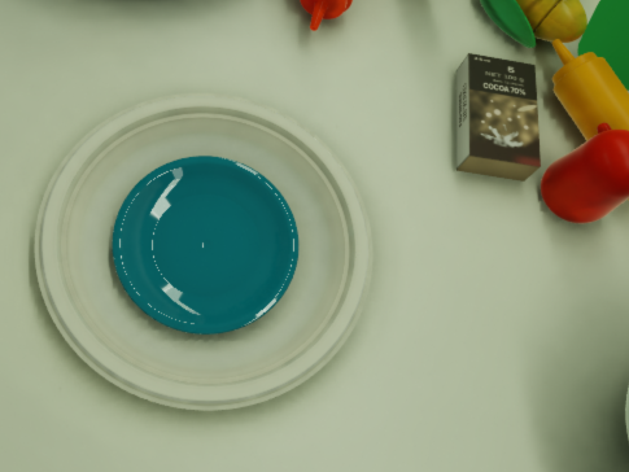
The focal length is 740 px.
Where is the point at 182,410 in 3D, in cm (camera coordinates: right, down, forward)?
(-6.7, 8.8, 37.1)

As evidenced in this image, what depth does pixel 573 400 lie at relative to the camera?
42.1 cm

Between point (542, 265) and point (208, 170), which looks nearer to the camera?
point (208, 170)

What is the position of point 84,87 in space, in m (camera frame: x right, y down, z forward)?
(-0.134, -0.087, 0.423)

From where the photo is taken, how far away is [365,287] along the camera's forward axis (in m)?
0.399

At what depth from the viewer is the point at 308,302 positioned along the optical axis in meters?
0.404

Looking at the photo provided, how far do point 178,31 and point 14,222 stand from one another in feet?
0.510

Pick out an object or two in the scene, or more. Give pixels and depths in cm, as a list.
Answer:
- small teal plate (177,248): 39.4 cm
- red toy pepper (593,183): 42.4 cm

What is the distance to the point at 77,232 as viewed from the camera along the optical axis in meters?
0.383

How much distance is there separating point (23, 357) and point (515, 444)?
261 millimetres

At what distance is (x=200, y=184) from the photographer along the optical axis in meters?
0.405

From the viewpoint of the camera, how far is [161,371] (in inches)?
14.24

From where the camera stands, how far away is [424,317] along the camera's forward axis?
41.9 cm

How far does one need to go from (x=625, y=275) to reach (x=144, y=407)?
11.58 inches

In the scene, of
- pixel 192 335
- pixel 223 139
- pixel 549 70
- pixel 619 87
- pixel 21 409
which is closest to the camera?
pixel 21 409

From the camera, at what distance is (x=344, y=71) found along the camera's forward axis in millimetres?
467

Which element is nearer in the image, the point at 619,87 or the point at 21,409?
the point at 21,409

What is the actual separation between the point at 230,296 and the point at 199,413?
62mm
